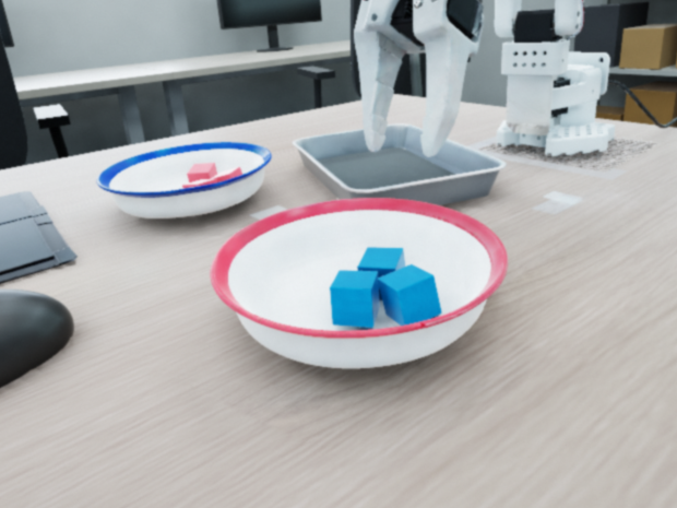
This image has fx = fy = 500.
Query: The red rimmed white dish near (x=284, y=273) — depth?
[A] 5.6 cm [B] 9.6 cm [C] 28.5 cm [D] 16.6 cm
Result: [C] 28.5 cm
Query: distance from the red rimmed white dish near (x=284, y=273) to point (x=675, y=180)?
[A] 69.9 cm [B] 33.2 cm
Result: [B] 33.2 cm
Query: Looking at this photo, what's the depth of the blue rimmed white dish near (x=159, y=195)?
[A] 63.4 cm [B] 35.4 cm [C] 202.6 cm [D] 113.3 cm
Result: [B] 35.4 cm
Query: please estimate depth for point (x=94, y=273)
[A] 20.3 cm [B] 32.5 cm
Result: [B] 32.5 cm
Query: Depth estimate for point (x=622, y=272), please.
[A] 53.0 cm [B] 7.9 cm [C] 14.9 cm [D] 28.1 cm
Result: [D] 28.1 cm
